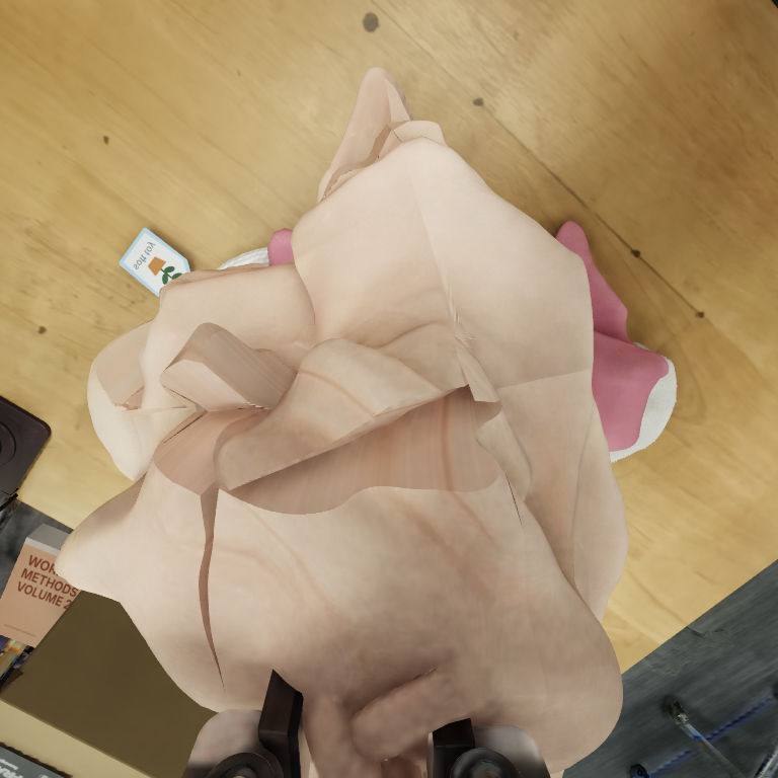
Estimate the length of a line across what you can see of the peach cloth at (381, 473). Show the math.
Real size ≈ 17.9 cm
Edges: (175, 278), (622, 702)
Size in the image = √((622 − 175)² + (702 − 278)²) = 616 px
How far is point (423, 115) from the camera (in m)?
0.31
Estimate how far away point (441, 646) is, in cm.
9.0
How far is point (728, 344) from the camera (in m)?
0.36
